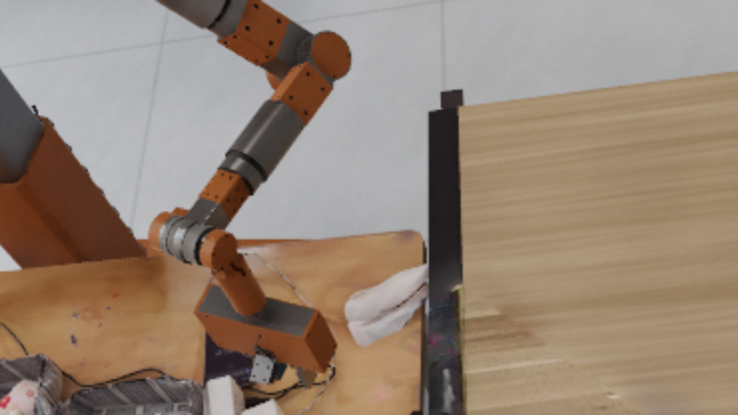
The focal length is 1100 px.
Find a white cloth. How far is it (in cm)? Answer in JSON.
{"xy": [383, 324], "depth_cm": 162.1}
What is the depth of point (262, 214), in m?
2.77
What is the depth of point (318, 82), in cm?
136.1
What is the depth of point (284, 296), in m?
1.69
